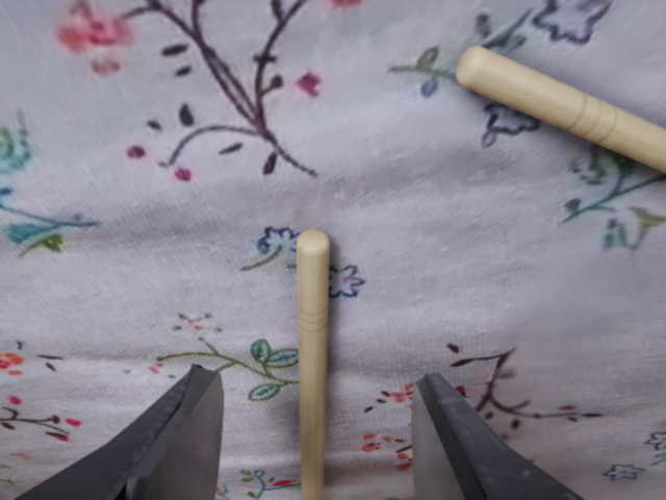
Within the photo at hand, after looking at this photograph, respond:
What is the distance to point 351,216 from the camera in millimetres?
132

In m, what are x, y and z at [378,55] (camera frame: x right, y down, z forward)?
(0.006, -0.026, 0.108)

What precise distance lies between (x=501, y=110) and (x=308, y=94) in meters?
0.028

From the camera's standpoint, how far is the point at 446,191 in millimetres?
128

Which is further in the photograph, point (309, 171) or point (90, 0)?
point (309, 171)

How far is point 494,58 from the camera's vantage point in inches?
4.04

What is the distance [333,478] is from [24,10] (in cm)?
14.1

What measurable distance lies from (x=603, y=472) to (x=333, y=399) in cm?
7.6

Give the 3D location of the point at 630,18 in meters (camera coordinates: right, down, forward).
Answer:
(0.039, -0.030, 0.102)

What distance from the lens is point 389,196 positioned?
5.06 inches

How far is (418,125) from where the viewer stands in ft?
0.384

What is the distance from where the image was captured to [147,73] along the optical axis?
111mm

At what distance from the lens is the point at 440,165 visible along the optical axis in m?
0.123

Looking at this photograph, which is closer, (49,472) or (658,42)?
(658,42)

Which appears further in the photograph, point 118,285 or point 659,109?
point 118,285

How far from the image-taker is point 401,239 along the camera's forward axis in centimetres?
13.7

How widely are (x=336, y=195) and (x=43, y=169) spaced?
4.6 cm
